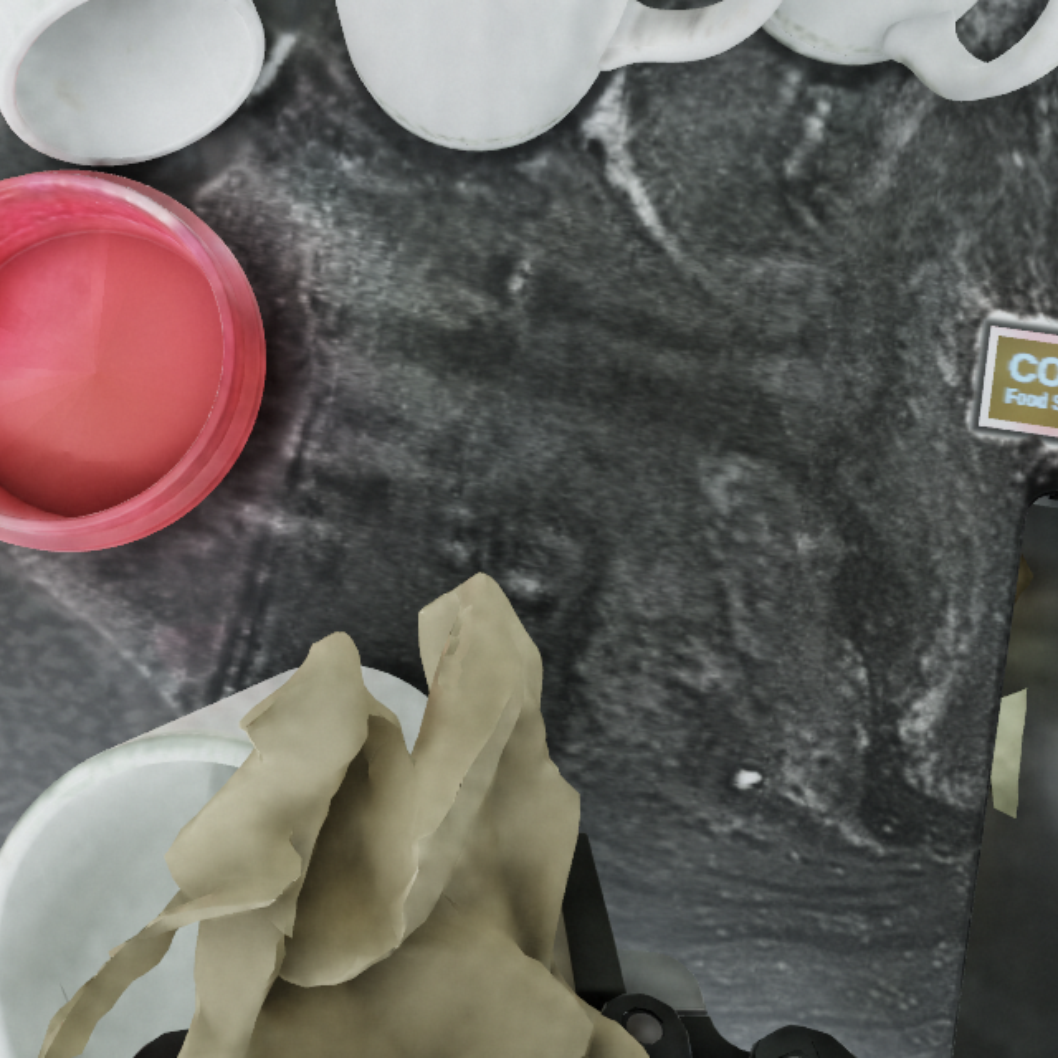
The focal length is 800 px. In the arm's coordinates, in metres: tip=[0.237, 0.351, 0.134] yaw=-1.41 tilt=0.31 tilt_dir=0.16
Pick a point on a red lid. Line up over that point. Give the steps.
Red lid: pixel (104, 404)
Going straight down, the gripper lands at: (472, 816)
Gap right in the image ≈ -0.101 m
Gap up in the image ≈ 0.102 m
Image right, in the arm's axes = (cos(yaw), sin(yaw)) = (cos(-1.41), sin(-1.41)) = (0.160, -0.987)
Image up, in the arm's axes = (-sin(yaw), cos(yaw)) = (0.987, 0.160)
Move = gap right × image right + gap up × image up = -0.101 × (0.160, -0.987) + 0.102 × (0.987, 0.160) = (0.085, 0.116) m
Target = tip + move = (0.237, 0.351) + (0.085, 0.116) = (0.322, 0.467) m
Distance to move = √(0.085² + 0.116²) = 0.144 m
Lined up to begin with (within 0.02 m)? 0.144 ≥ 0.02, so no
